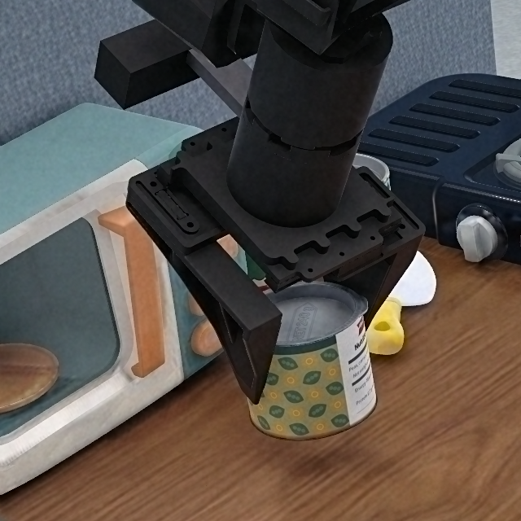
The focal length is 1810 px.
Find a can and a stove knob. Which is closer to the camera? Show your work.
Can: at (330, 400), depth ~ 90.2 cm
Stove knob: at (482, 232), depth ~ 111.7 cm
Comparison: 90.2 < 111.7
Answer: can
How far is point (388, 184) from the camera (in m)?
1.142
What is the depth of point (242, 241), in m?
0.856
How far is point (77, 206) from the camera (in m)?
0.946
